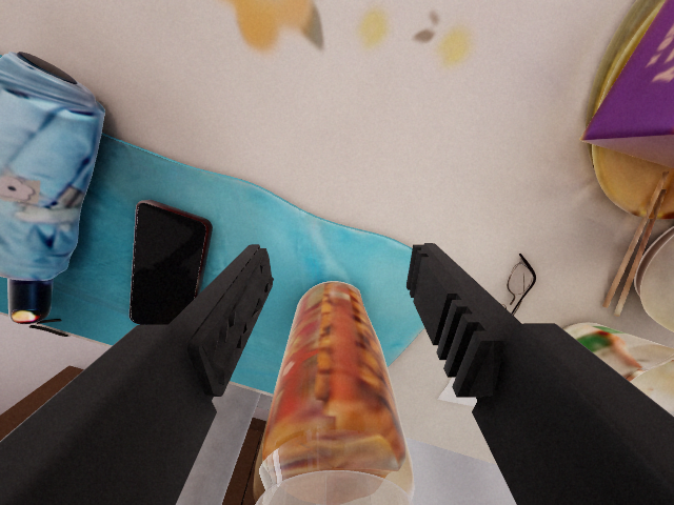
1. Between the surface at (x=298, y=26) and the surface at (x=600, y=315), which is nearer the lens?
The surface at (x=298, y=26).
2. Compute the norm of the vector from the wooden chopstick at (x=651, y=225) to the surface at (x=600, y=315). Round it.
5 in.
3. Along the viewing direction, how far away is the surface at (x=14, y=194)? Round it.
7 in.
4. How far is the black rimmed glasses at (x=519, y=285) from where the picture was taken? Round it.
11 in.
